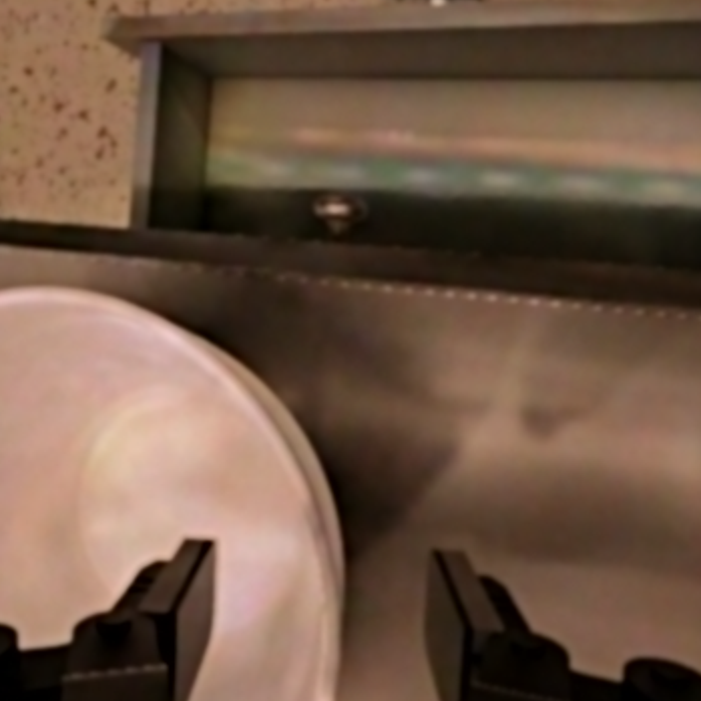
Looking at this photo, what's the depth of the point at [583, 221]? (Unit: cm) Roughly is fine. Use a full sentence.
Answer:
From the lens, the point at [583, 221] is about 61 cm away.
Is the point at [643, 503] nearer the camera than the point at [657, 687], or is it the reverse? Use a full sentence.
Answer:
In this photo, of the point at [643, 503] and the point at [657, 687], the one closer to the camera is the point at [657, 687].
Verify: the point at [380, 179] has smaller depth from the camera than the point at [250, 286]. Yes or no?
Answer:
No.
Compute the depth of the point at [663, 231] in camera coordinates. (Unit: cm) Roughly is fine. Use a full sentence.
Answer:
In this image, the depth of the point at [663, 231] is roughly 59 cm.
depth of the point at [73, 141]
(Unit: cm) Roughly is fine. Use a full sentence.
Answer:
The estimated depth of the point at [73, 141] from the camera is 119 cm.
